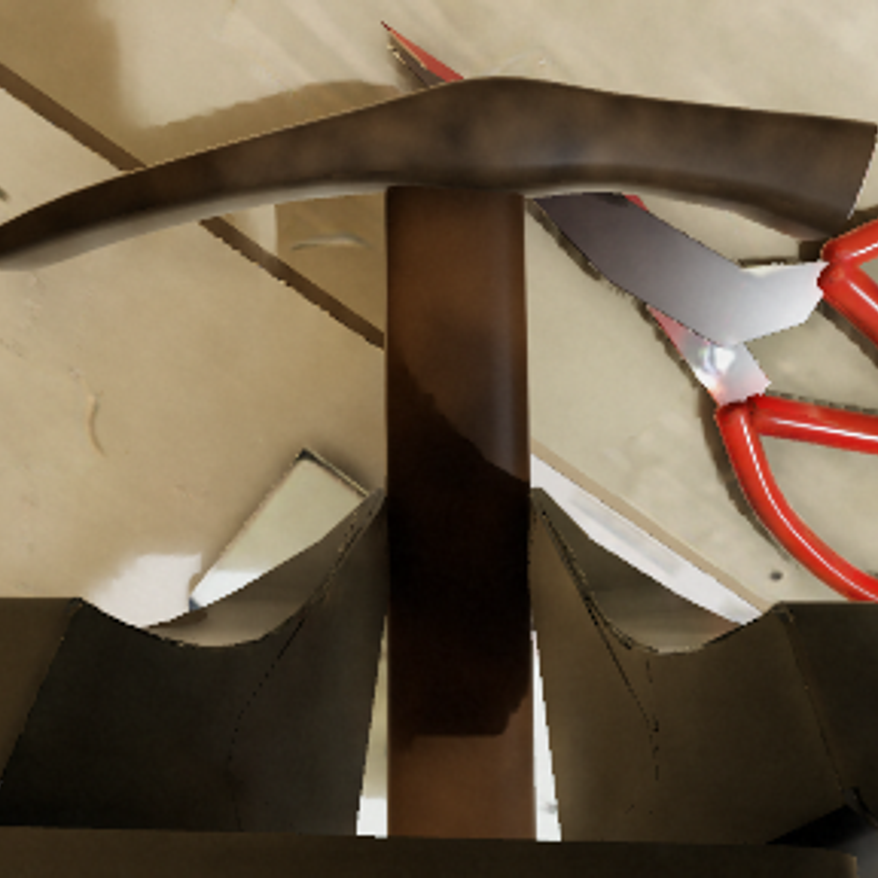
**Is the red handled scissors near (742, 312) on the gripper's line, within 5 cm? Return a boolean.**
False

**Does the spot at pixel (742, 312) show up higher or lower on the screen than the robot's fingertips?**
Higher.

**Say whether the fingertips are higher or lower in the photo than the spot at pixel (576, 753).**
Higher.

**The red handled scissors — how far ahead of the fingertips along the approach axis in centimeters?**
6.0 cm.

